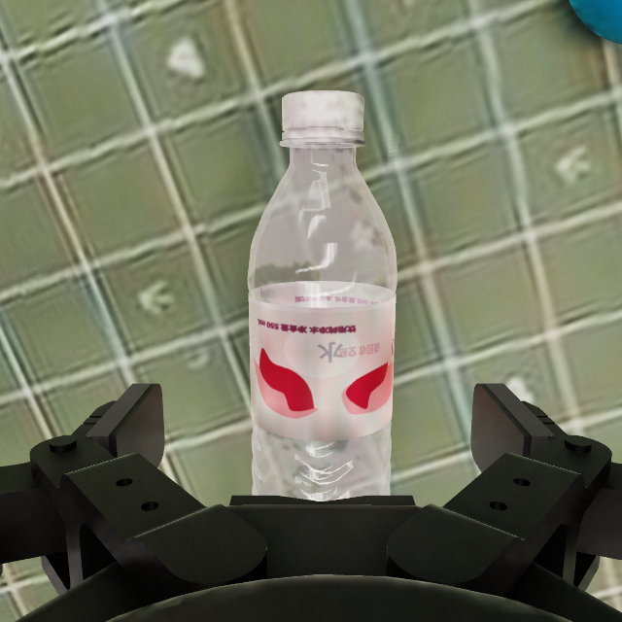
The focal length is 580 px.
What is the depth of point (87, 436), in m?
0.118
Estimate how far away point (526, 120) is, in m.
0.250
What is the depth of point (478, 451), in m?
0.153
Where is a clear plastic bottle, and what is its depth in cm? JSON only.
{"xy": [310, 287], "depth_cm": 20.4}
